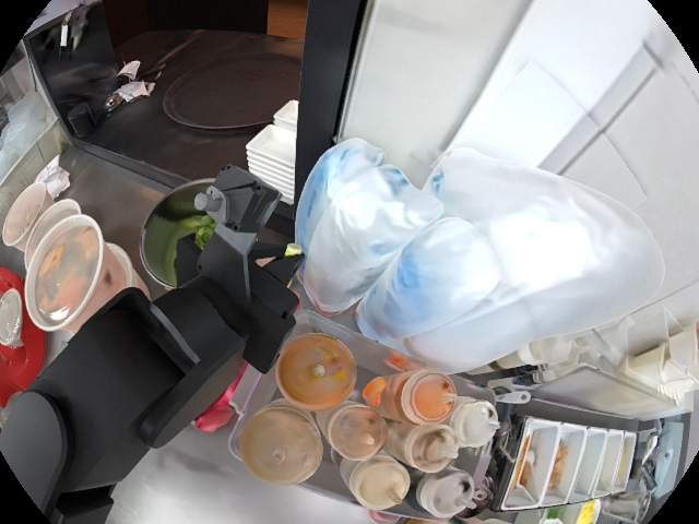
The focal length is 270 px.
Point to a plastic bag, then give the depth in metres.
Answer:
(424, 297), 0.199 metres

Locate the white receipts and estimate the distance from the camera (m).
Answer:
(54, 180), 0.339 m

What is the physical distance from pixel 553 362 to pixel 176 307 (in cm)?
33.7

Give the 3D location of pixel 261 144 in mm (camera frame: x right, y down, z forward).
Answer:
(-120, -161, 338)

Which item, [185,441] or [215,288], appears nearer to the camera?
[215,288]

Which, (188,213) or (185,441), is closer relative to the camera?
(185,441)

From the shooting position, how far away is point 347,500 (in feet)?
0.628

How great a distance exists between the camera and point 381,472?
174mm

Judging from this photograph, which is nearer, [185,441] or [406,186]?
[406,186]

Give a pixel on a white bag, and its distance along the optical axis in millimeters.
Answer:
[597,266], 111 millimeters

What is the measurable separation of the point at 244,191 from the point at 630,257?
0.667 ft

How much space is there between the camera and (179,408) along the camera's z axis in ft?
0.329

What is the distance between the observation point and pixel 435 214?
16.4 centimetres

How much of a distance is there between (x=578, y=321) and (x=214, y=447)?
1.350 ft

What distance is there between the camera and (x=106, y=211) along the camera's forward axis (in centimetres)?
37.9

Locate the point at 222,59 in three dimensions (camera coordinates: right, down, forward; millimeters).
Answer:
(-358, -571, 564)

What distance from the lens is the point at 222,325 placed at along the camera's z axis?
13.7 centimetres

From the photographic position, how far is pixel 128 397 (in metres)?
0.084

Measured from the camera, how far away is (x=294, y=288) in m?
0.394

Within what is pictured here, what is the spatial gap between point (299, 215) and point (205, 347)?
145mm
